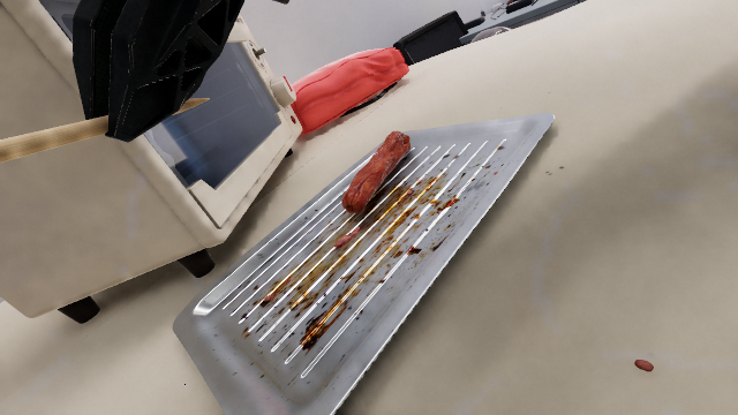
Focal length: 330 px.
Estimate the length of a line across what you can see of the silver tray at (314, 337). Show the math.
Actual size ≈ 21.8 cm
Edge pixels: (214, 396), (551, 114)
Apparent size = √((551 − 214)² + (396 − 114)²) = 439 px
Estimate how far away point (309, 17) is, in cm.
87.6
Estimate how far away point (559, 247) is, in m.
0.119
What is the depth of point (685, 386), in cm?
7.2
